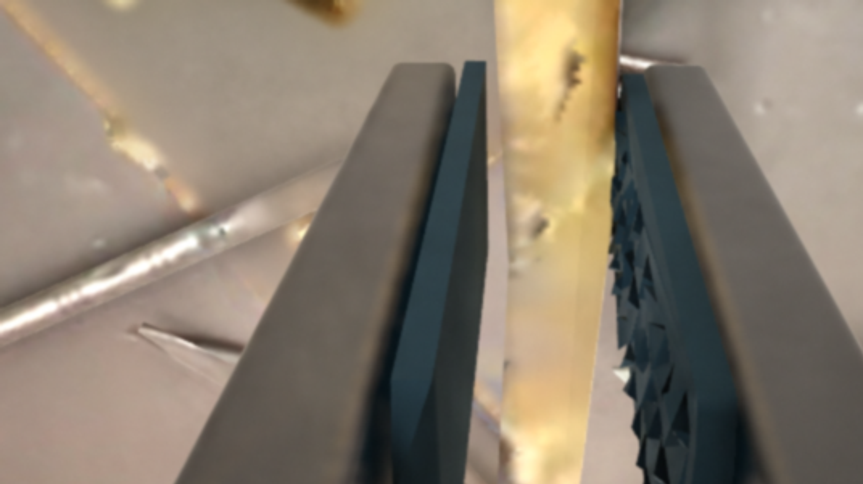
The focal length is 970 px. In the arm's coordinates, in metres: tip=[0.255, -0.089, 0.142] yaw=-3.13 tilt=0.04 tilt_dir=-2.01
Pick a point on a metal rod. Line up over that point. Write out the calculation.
Metal rod: pixel (44, 312)
Going straight down, the gripper lands at: (537, 25)
Gap right in the picture ≈ -0.084 m
Gap up in the picture ≈ -0.048 m
Picture right, in the arm's axes = (cos(yaw), sin(yaw)) = (cos(-3.13), sin(-3.13)) = (-1.000, -0.012)
Picture up, in the arm's axes = (-sin(yaw), cos(yaw)) = (0.012, -1.000)
Move = gap right × picture right + gap up × picture up = -0.084 × (-1.000, -0.012) + (-0.048) × (0.012, -1.000) = (0.083, 0.049) m
Goal = tip + move = (0.255, -0.089) + (0.083, 0.049) = (0.338, -0.040) m
Distance to move = √(0.083² + 0.049²) = 0.096 m
Lined up before the move (within 0.02 m)? 0.096 ≥ 0.02, so no
